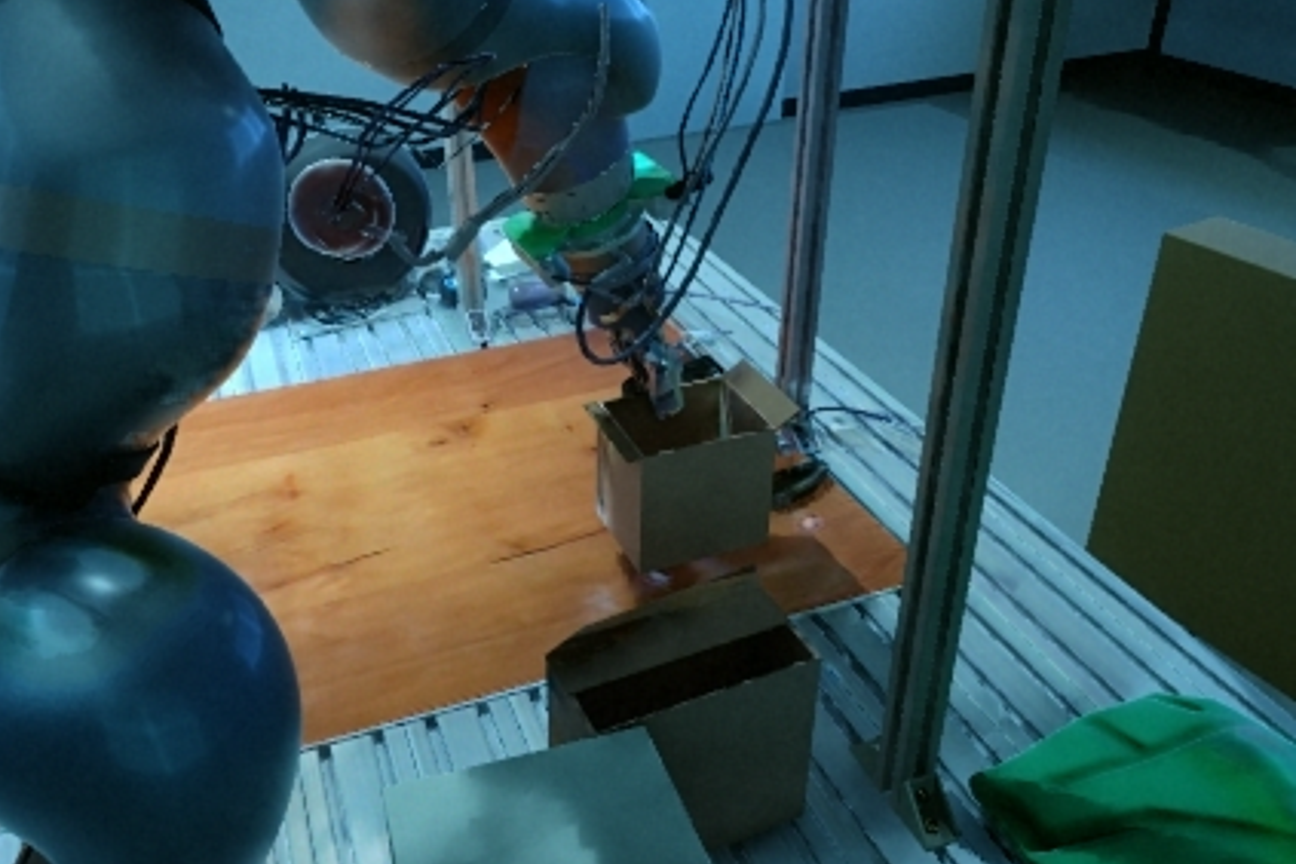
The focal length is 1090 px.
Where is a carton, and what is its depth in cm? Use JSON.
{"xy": [657, 516], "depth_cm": 95.5}
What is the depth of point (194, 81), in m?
0.445
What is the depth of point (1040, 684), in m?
0.921
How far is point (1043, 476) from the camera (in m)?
2.411
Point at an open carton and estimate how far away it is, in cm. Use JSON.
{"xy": [675, 654], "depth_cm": 73.9}
